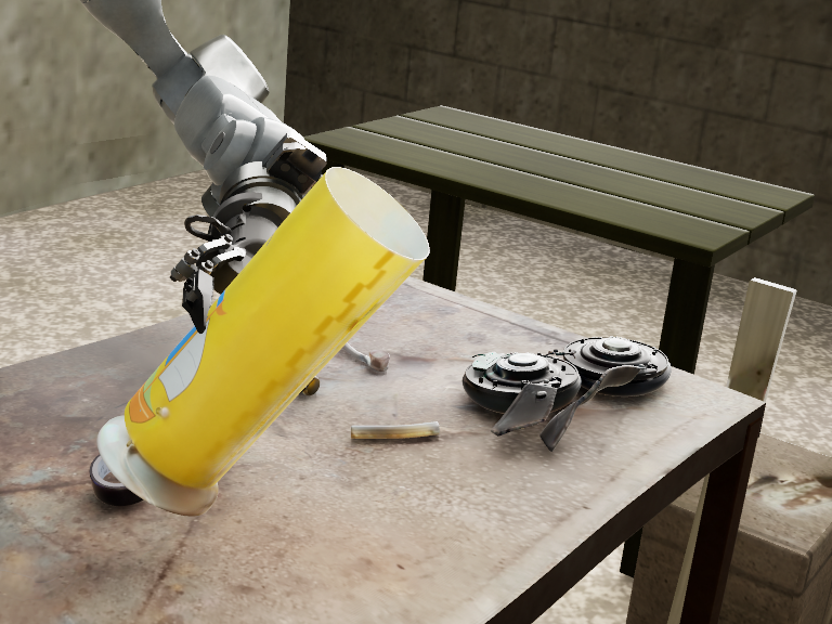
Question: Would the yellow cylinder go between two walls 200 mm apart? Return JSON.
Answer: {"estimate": true}

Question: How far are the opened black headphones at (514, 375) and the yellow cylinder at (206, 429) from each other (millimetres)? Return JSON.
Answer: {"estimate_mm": 405}

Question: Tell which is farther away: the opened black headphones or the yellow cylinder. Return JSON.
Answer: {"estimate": "opened black headphones"}

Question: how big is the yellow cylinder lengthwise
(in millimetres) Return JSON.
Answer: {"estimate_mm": 281}

